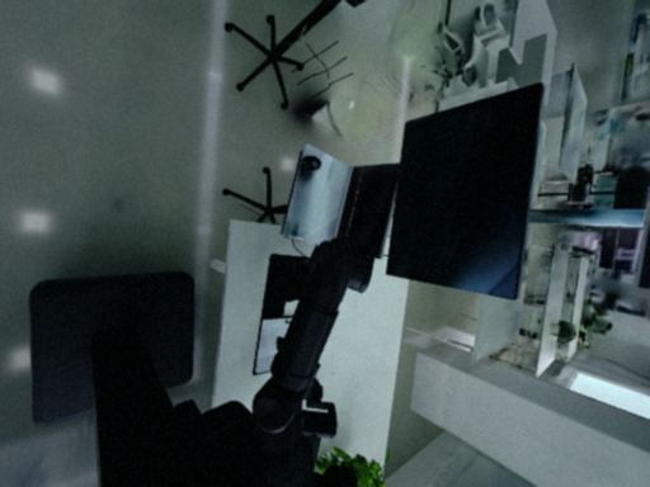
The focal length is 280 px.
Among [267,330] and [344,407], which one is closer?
[267,330]

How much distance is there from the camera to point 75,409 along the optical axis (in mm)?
1160

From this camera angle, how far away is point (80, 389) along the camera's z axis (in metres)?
1.165

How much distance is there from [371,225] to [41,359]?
4.494 ft

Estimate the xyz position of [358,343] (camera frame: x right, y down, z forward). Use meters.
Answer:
(0.186, 0.550, 1.542)

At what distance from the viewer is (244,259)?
1054mm

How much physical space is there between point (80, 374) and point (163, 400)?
68.8 cm

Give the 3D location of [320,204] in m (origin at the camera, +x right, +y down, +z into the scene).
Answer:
(-0.017, -0.151, 1.091)

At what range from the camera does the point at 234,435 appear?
0.597m

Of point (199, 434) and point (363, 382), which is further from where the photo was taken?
point (363, 382)

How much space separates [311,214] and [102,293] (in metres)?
0.955

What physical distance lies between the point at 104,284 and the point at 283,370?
1080 mm

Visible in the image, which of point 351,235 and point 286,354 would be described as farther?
point 351,235

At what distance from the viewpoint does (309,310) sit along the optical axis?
20.75 inches

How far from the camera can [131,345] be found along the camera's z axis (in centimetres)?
108.7

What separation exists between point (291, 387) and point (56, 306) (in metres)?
1.128

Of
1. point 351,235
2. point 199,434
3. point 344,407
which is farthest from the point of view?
point 344,407

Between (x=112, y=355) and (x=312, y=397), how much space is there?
28.94 inches

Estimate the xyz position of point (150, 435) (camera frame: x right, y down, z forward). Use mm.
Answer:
(-409, 450, 654)

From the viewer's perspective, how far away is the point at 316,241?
3.608 feet

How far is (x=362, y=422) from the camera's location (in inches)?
64.37

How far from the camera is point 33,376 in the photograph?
3.532ft

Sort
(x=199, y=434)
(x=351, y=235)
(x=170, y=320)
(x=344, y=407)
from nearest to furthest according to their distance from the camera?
(x=199, y=434) → (x=351, y=235) → (x=170, y=320) → (x=344, y=407)
